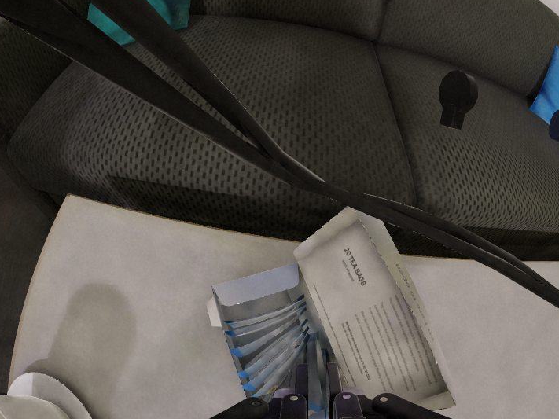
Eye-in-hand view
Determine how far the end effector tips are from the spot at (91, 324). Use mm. 232mm
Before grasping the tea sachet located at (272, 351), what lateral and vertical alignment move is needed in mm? Left 30mm, then up 14mm
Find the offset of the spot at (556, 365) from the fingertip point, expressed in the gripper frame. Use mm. Right 365mm, then down 135mm, then forward 94mm
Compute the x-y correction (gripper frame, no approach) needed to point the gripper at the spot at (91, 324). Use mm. Left 226mm, then down 12mm
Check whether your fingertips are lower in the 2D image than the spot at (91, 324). Yep
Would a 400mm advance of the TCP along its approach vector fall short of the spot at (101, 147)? Nope
